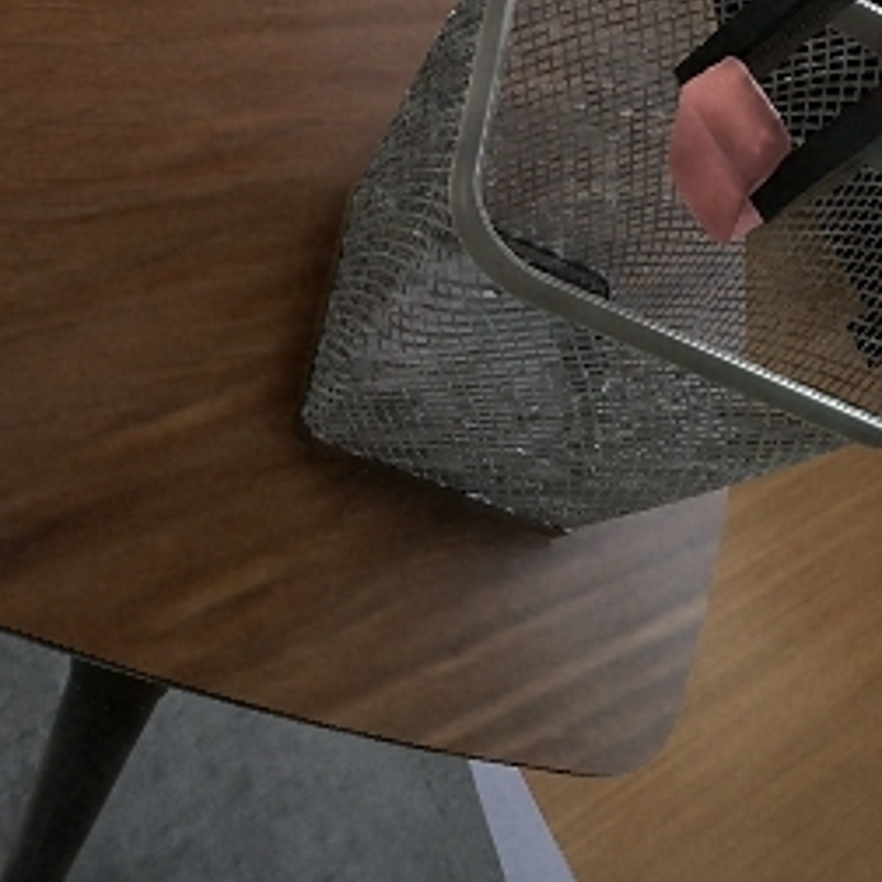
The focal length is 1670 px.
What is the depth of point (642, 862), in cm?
145.7
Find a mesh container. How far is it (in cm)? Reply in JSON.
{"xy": [512, 397], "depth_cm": 30.4}
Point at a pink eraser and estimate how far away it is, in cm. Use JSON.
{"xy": [719, 166], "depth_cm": 28.4}
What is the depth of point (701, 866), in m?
1.486
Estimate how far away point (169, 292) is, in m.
0.349
